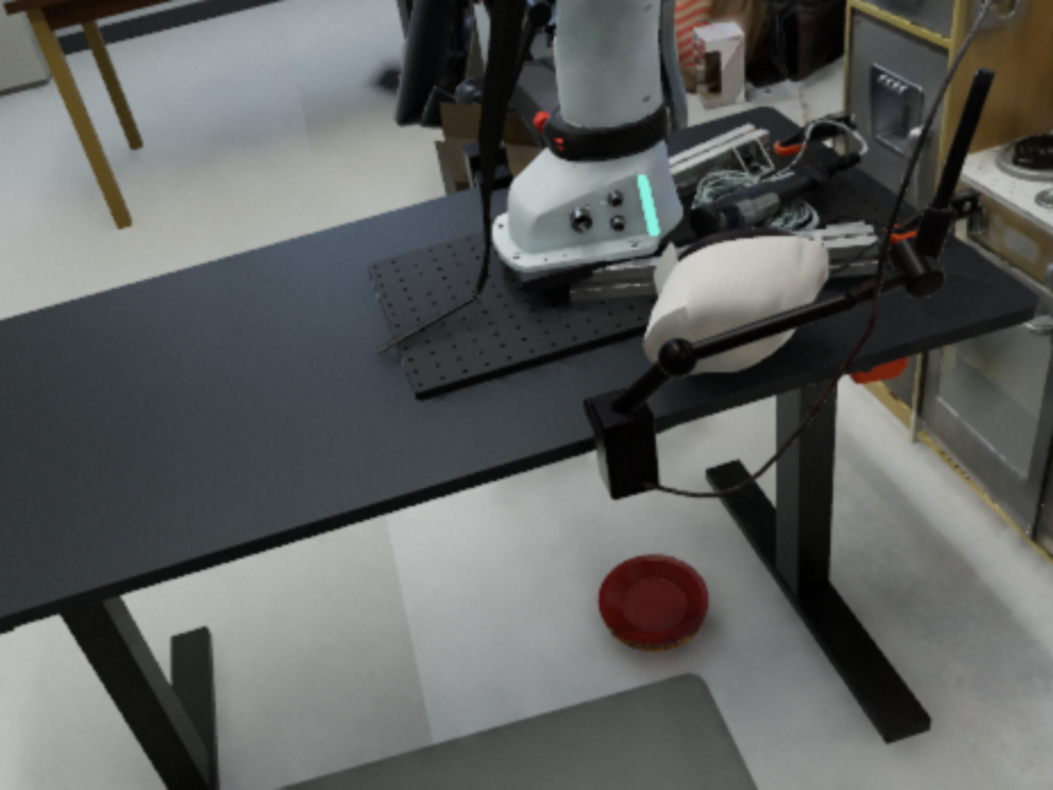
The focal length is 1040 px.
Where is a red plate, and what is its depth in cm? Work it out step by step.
Location: (643, 591)
Edge pixels: (599, 599), (708, 599)
Apparent size = 708 − 599 = 109 px
Physical size ≈ 17.3 cm
Depth = focal length × physical size / apparent size = 1040 × 17.3 / 109 = 165.1 cm
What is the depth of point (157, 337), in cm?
132.7
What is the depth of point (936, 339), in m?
1.042
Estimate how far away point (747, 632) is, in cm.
164.7
